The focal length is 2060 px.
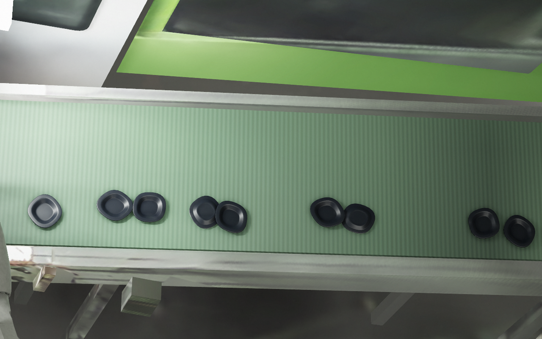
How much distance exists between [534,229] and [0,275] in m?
1.115

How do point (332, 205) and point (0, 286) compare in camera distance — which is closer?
point (0, 286)

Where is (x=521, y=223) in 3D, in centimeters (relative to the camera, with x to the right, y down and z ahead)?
(49.0, 10.6, 402.3)

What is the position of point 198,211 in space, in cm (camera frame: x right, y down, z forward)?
(-13.7, 8.0, 391.1)

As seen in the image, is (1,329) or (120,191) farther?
(120,191)

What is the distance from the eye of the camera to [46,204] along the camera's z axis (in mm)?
3868

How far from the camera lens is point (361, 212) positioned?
396.9 cm

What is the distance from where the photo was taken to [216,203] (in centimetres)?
392.9

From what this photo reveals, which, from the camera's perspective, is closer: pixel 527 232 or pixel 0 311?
pixel 0 311

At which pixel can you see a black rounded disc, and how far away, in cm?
[526, 231], 401.9 cm

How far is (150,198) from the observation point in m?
3.908

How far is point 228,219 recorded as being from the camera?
391.8 cm

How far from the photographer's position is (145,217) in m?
3.886

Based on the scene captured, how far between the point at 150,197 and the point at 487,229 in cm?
66.1

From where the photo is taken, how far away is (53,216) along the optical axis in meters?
3.858

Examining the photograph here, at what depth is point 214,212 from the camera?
12.844 feet

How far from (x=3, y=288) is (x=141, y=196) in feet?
1.631

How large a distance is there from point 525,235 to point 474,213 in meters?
0.108
